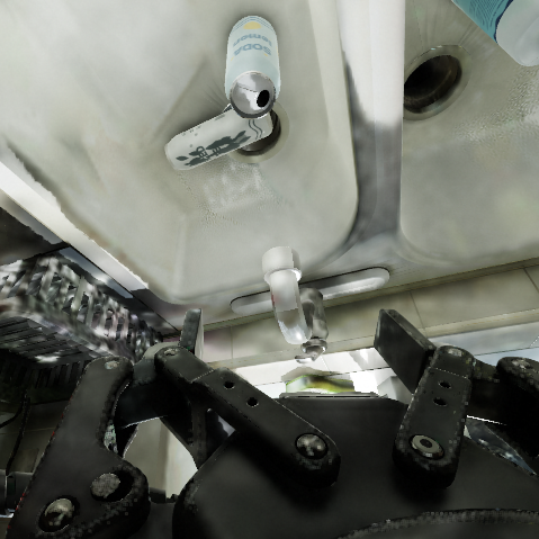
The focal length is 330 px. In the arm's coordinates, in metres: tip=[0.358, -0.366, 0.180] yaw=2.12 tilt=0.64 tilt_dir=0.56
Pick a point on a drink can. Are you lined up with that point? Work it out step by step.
Drink can: pixel (261, 92)
Going straight down, the gripper lands at: (256, 74)
Gap right in the picture ~ 0.007 m
Gap up in the picture ~ -0.018 m
Picture right, in the arm's axes = (cos(yaw), sin(yaw)) = (cos(2.12), sin(2.12)) = (-0.522, 0.853)
Picture up, in the arm's axes = (-sin(yaw), cos(yaw)) = (-0.853, -0.522)
Move = gap right * picture right + gap up * picture up = 0.007 * (-0.522, 0.853) + (-0.018) * (-0.853, -0.522) = (0.012, 0.015) m
New position = tip + move = (0.358, -0.366) + (0.012, 0.015) = (0.370, -0.351) m
Length of the move = sqrt(0.012**2 + 0.015**2) = 0.019 m
Lined up (within 0.02 m)? 0.019 < 0.02, so yes
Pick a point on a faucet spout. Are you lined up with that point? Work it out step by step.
Faucet spout: pixel (285, 306)
Going straight down, the gripper lands at: (256, 74)
Gap right in the picture ~ 0.012 m
Gap up in the picture ~ -0.060 m
Picture right, in the arm's axes = (cos(yaw), sin(yaw)) = (cos(2.12), sin(2.12)) = (-0.522, 0.853)
Picture up, in the arm's axes = (-sin(yaw), cos(yaw)) = (-0.853, -0.522)
Move = gap right * picture right + gap up * picture up = 0.012 * (-0.522, 0.853) + (-0.060) * (-0.853, -0.522) = (0.045, 0.042) m
New position = tip + move = (0.358, -0.366) + (0.045, 0.042) = (0.403, -0.324) m
Length of the move = sqrt(0.045**2 + 0.042**2) = 0.062 m
Lined up (within 0.02 m)? 0.062 >= 0.02, so no
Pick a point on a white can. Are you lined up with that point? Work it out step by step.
White can: pixel (230, 125)
Going straight down, the gripper lands at: (256, 74)
Gap right in the picture ~ -0.025 m
Gap up in the picture ~ -0.098 m
Picture right, in the arm's axes = (cos(yaw), sin(yaw)) = (cos(2.12), sin(2.12)) = (-0.522, 0.853)
Picture up, in the arm's axes = (-sin(yaw), cos(yaw)) = (-0.853, -0.522)
Move = gap right * picture right + gap up * picture up = -0.025 * (-0.522, 0.853) + (-0.098) * (-0.853, -0.522) = (0.097, 0.030) m
New position = tip + move = (0.358, -0.366) + (0.097, 0.030) = (0.455, -0.336) m
Length of the move = sqrt(0.097**2 + 0.030**2) = 0.102 m
Lined up (within 0.02 m)? 0.102 >= 0.02, so no
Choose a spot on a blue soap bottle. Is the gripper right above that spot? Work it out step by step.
Blue soap bottle: pixel (519, 6)
Going straight down, the gripper lands at: (256, 74)
Gap right in the picture ~ 0.249 m
Gap up in the picture ~ 0.047 m
Picture right, in the arm's axes = (cos(yaw), sin(yaw)) = (cos(2.12), sin(2.12)) = (-0.522, 0.853)
Picture up, in the arm's axes = (-sin(yaw), cos(yaw)) = (-0.853, -0.522)
Move = gap right * picture right + gap up * picture up = 0.249 * (-0.522, 0.853) + 0.047 * (-0.853, -0.522) = (-0.170, 0.188) m
New position = tip + move = (0.358, -0.366) + (-0.170, 0.188) = (0.188, -0.178) m
Length of the move = sqrt((-0.170)**2 + 0.188**2) = 0.253 m
Lined up (within 0.02 m)? 0.253 >= 0.02, so no
